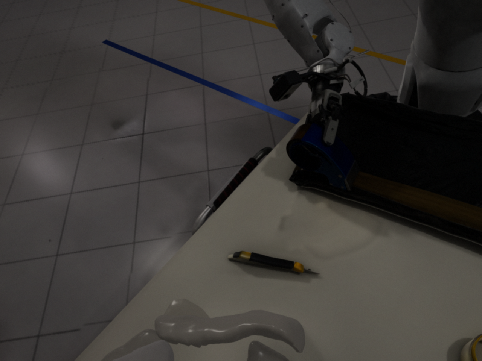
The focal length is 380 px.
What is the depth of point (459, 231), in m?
0.69
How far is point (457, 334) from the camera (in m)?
0.63
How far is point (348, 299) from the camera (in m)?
0.69
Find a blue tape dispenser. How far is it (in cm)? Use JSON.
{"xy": [345, 168], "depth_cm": 76.2}
